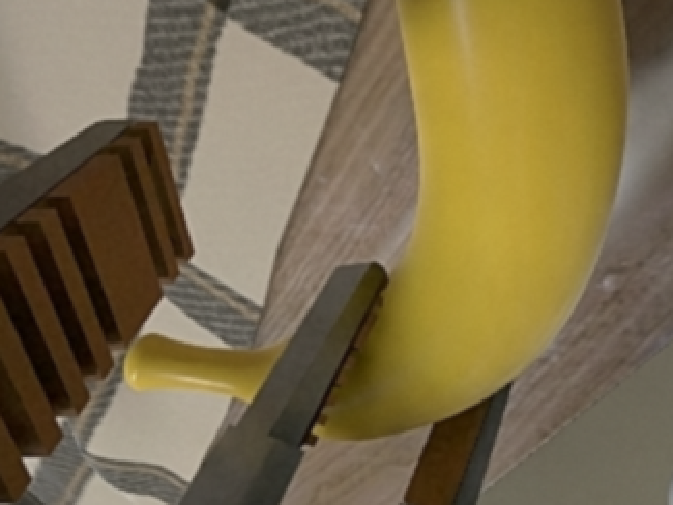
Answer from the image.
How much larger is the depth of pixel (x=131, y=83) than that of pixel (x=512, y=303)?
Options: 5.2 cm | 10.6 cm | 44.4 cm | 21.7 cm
21.7 cm
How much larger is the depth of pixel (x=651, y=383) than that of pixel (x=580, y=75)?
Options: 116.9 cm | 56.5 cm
116.9 cm
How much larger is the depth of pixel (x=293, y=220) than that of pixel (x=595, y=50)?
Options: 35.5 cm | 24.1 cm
24.1 cm
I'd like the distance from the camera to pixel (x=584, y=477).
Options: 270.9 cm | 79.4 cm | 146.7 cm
146.7 cm
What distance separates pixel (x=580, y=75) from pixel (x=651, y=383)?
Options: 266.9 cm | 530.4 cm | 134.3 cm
134.3 cm
